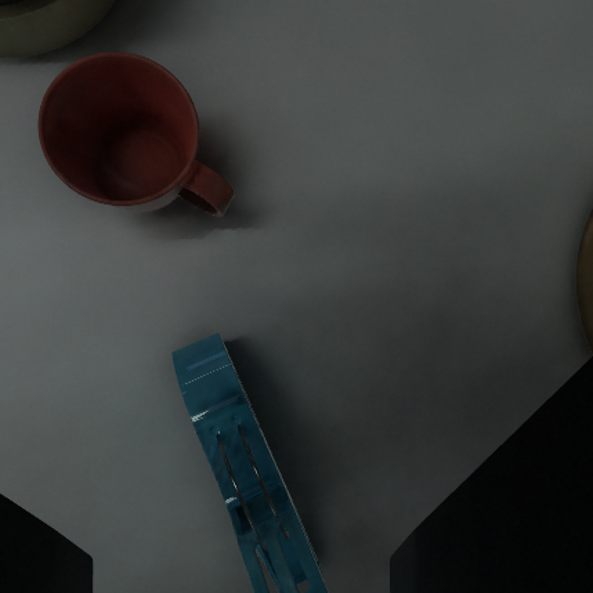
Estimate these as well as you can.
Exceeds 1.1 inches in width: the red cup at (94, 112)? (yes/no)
Yes
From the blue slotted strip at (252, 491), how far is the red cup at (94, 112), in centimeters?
It comes to 16.8 centimeters.
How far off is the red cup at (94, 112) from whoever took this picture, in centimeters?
Approximately 17.7 centimeters.
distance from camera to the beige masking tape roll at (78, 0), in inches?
7.0 inches or so.
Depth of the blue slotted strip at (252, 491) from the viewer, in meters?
Estimated at 0.153 meters.
